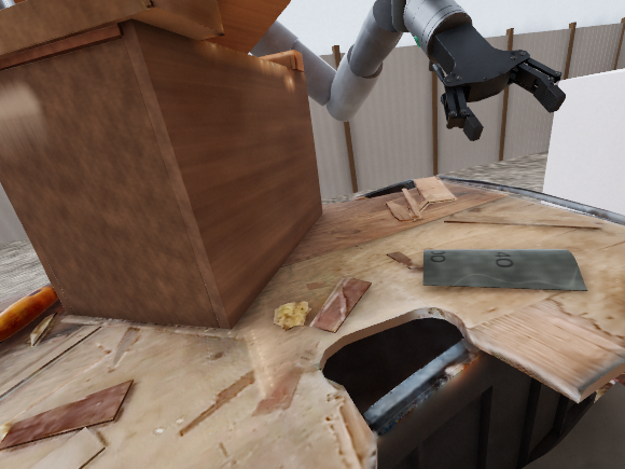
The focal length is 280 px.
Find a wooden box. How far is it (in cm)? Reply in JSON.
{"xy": [193, 181], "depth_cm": 19.2}
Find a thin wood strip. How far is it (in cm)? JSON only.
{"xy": [561, 222], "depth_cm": 29.4}
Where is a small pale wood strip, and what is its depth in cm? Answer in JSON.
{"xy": [63, 463], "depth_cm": 15.4}
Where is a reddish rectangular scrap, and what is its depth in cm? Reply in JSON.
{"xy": [336, 318], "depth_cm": 22.1}
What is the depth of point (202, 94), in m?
0.200
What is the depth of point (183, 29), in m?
0.175
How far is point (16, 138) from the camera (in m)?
0.208
